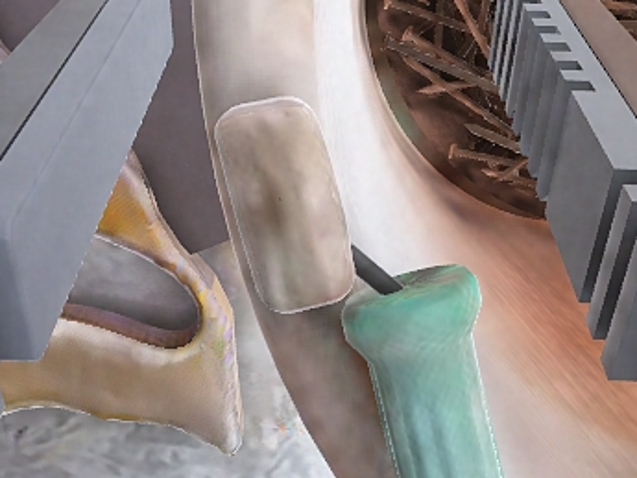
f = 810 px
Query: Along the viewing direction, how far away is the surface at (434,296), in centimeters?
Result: Roughly 9.9 centimeters.
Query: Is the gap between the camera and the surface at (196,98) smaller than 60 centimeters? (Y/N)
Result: Y
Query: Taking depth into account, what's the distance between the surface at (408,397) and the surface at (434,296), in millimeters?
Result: roughly 13 millimeters
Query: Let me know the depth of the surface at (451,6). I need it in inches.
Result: 10.6 inches, roughly.
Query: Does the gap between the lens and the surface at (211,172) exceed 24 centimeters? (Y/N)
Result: Y
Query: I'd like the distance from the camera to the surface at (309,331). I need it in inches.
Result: 4.5 inches or so.
